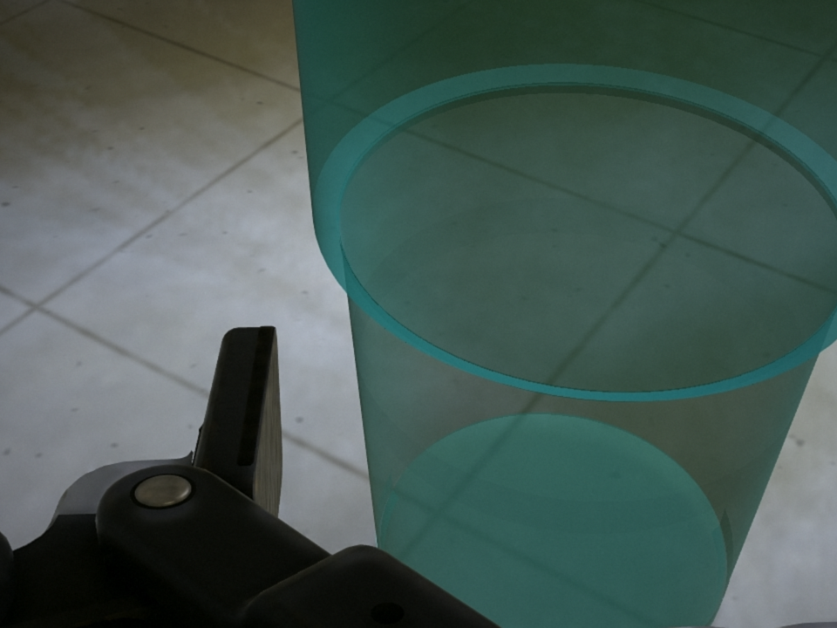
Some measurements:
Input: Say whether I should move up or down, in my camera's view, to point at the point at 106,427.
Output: down
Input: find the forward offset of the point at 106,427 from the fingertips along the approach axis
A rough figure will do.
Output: approximately 0.07 m
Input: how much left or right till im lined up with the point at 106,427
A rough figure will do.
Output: 0.09 m to the left
